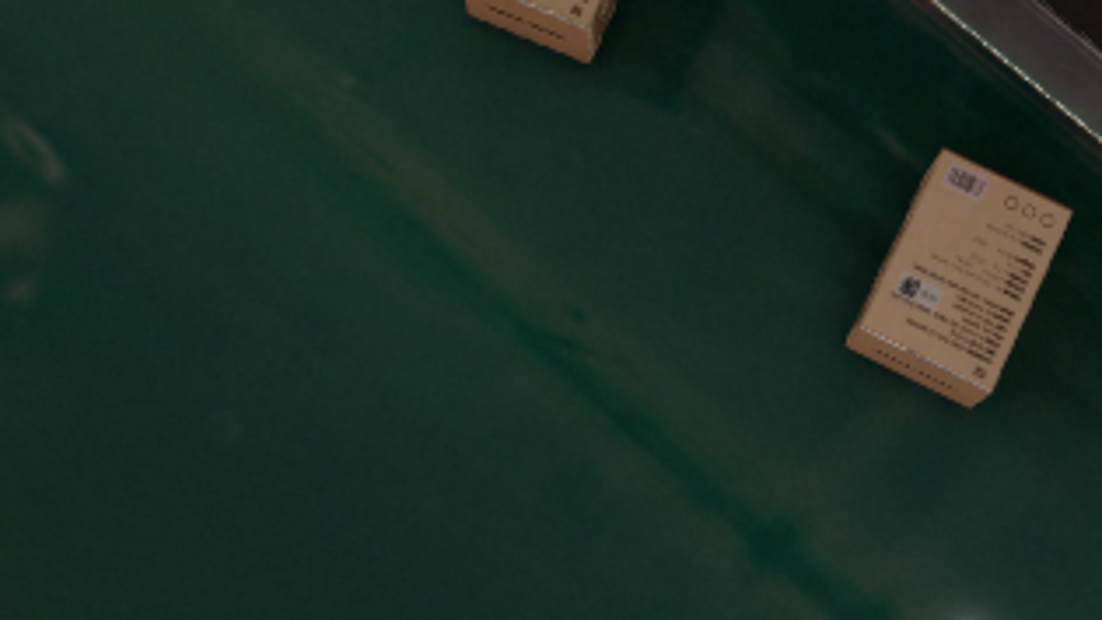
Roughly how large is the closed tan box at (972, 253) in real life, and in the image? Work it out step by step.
Physical size ≈ 11.6 cm
Endpoints: (913, 378), (1008, 179)
Size in the image = √((1008 − 913)² + (378 − 179)²) = 221 px
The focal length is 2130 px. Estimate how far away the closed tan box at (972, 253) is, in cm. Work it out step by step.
Distance from the camera = focal length × physical size / size in the image = 2130 × 11.6 / 221 = 111.8 cm
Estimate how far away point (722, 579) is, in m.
1.09
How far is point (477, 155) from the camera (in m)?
1.15
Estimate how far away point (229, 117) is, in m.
1.16
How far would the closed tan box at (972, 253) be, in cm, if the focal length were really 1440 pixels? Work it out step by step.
Distance from the camera = focal length × physical size / size in the image = 1440 × 11.6 / 221 = 75.6 cm
